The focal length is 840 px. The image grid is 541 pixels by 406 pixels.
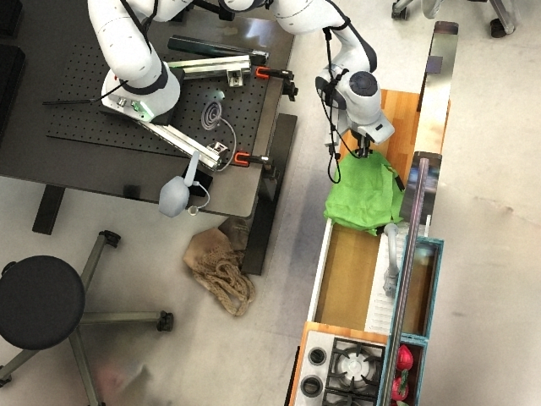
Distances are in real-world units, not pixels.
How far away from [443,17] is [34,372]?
77.93 inches

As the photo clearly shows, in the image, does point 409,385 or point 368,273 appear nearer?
point 409,385

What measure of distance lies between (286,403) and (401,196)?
65.6 centimetres

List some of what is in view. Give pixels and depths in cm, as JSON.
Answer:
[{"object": "toy radish", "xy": [407, 356], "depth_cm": 208.3}, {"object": "grey faucet", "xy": [391, 235], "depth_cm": 213.3}, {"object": "stool", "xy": [25, 315], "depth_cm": 258.7}]

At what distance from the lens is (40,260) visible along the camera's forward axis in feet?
8.658

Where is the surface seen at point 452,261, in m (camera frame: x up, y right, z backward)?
(-0.201, 0.623, -2.886)

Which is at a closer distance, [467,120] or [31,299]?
[31,299]

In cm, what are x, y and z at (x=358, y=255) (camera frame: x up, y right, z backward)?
(-15.1, 25.6, -244.6)

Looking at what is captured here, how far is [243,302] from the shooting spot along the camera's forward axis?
2.913m

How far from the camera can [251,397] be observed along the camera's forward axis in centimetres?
282.8

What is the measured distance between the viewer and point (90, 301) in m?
3.008

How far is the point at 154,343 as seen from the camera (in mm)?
2928

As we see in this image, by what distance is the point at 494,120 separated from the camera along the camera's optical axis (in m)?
3.030

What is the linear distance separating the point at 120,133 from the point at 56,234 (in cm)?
85.5

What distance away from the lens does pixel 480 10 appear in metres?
3.177

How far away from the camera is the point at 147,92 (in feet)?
7.316

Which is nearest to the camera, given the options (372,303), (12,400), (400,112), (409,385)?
(409,385)

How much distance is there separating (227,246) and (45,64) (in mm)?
895
